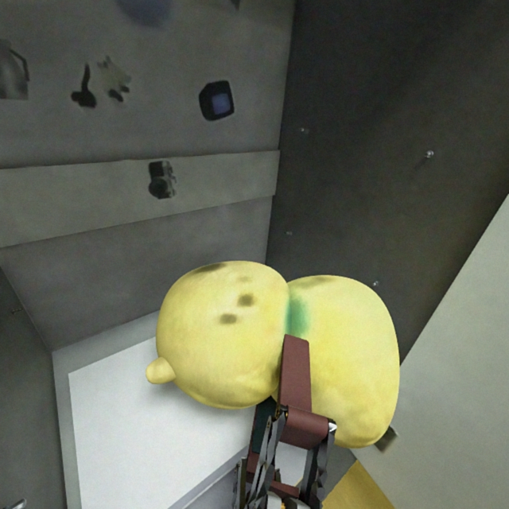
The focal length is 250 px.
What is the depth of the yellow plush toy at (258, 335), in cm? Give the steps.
Actual size ≈ 20.4 cm
Endpoints: (161, 305), (399, 379)
Size in pixels = sqrt((399 - 161)^2 + (379 - 305)^2) = 249 px
Depth = focal length * actual size / size in pixels = 250 * 20.4 / 249 = 20.5 cm
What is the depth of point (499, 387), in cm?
22.7
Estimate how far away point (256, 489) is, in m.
0.14
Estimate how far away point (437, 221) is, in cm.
25.5
